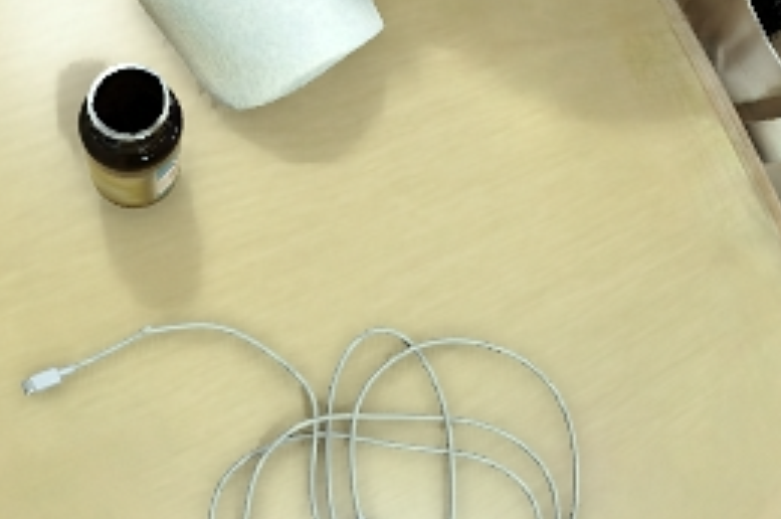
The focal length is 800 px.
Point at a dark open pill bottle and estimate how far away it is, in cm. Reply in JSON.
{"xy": [137, 107], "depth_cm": 38.4}
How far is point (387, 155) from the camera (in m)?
0.439
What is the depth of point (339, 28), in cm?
39.4
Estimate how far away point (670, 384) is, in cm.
44.6
